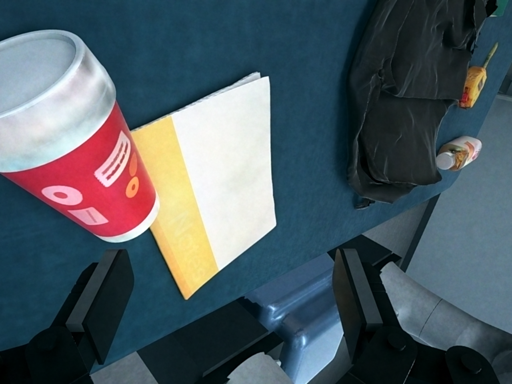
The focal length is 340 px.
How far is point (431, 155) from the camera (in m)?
0.596
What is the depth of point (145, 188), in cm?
22.8
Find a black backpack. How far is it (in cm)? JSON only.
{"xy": [421, 62], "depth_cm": 50.0}
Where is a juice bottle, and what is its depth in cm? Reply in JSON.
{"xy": [464, 151], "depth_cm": 80.1}
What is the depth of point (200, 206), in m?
0.338
